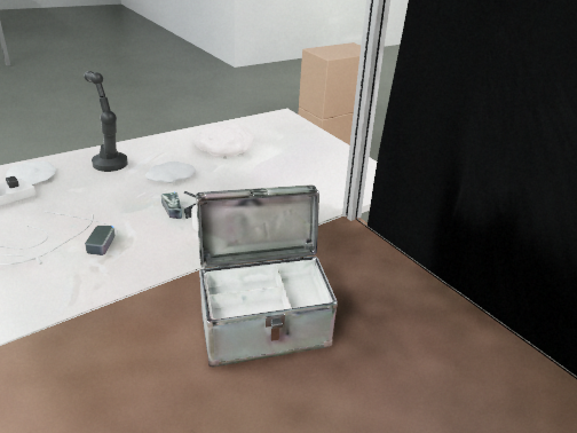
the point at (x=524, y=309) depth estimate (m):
1.076
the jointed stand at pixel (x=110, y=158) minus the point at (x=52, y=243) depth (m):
0.301
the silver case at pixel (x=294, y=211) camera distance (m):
1.105
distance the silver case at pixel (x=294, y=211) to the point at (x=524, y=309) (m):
0.540
